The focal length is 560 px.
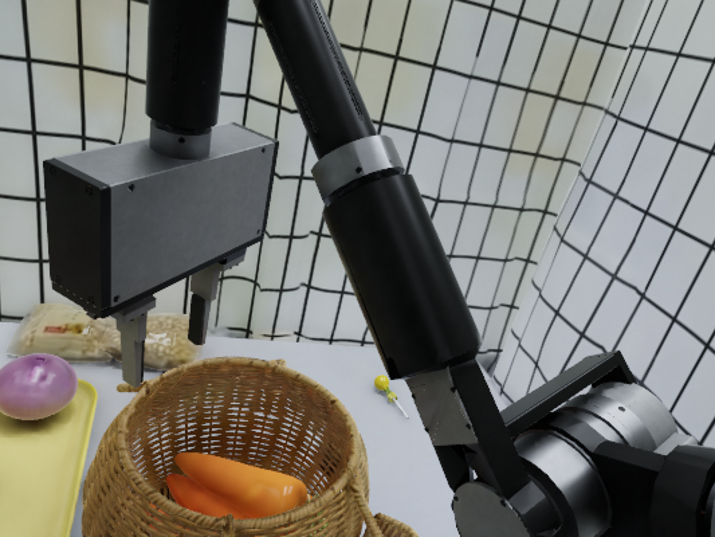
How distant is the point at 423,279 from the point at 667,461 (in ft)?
0.448

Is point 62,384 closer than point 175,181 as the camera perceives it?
No

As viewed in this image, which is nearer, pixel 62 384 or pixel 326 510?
pixel 326 510

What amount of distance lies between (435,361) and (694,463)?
12.0 centimetres

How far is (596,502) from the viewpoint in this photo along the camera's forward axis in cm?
27.5

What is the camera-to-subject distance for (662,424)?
315mm

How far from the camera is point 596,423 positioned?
0.304 metres

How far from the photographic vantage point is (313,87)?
289 mm

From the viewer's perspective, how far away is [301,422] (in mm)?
605

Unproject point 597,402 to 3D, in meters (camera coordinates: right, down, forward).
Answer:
(0.139, 0.077, 0.318)

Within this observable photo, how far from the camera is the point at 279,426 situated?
2.013ft

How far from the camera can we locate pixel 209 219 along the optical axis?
0.376 m

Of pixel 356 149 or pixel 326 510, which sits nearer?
pixel 356 149

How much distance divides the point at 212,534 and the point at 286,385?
200 mm

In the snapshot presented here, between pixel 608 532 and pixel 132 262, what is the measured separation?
300mm

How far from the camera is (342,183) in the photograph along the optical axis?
0.917 ft

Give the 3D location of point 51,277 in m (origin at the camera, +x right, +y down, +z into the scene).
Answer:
(-0.181, 0.005, 0.336)
